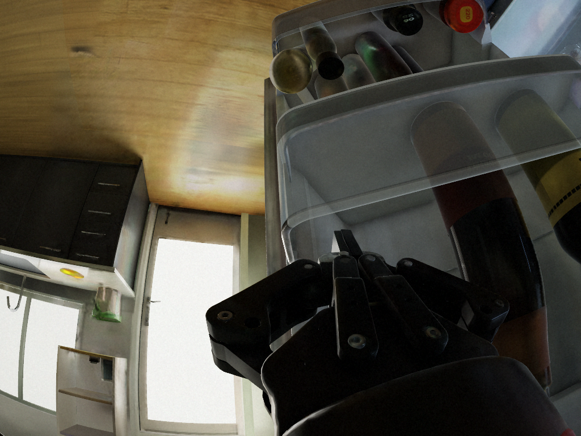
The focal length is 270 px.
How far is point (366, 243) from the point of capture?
13.44 inches

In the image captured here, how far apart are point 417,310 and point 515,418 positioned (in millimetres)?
59

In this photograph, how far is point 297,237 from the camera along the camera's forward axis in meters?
0.211

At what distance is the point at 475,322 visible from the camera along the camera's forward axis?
0.267 feet

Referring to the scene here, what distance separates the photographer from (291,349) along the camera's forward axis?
0.073 meters

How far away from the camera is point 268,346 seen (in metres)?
0.083

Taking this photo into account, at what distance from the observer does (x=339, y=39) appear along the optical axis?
0.374m

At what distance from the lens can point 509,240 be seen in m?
0.123

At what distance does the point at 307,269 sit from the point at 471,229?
112 mm

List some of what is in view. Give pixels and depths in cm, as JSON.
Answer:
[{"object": "dark bottle", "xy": [375, 47], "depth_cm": 32.4}]

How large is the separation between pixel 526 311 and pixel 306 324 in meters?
0.131

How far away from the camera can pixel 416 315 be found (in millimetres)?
79

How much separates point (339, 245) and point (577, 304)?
324 millimetres

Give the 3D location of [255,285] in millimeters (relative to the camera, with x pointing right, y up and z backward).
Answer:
(-14, -27, -104)

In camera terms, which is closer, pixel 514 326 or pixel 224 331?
pixel 224 331

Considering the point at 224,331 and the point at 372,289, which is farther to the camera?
the point at 372,289

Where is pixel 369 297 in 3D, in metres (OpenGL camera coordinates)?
(0.034, -0.034, -0.109)
